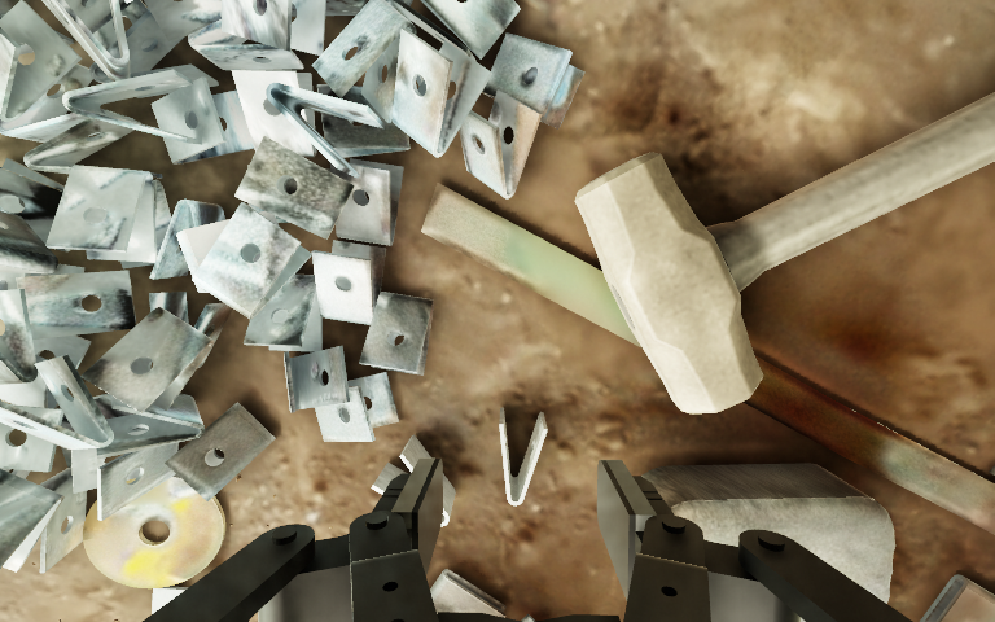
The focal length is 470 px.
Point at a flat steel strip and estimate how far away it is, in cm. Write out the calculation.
Pixel: (779, 401)
Edges: (864, 466), (885, 426)
Size in pixels = sqrt((885 - 864)^2 + (466 - 426)^2) = 45 px
Actual size: about 2.4 cm
Depth = focal length * actual size / size in pixels = 470 * 2.4 / 45 = 25.1 cm
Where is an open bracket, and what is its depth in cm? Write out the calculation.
Pixel: (266, 182)
Edges: (280, 217), (309, 160)
Size in pixels = sqrt((309 - 280)^2 + (217 - 160)^2) = 64 px
Actual size: about 2.8 cm
Depth = focal length * actual size / size in pixels = 470 * 2.8 / 64 = 20.6 cm
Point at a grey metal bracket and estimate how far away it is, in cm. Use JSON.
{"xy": [530, 459], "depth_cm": 24.0}
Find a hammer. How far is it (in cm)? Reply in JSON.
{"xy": [669, 303], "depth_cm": 20.3}
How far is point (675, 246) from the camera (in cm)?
19.9
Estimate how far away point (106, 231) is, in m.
0.202
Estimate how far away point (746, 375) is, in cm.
20.9
